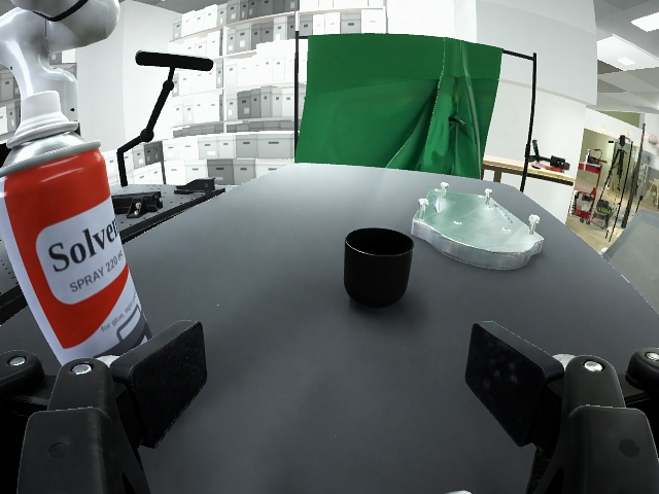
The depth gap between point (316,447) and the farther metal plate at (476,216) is 26.5 centimetres.
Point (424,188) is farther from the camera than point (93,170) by 54.0 centimetres.
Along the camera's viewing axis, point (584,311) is 20.8 centimetres out.
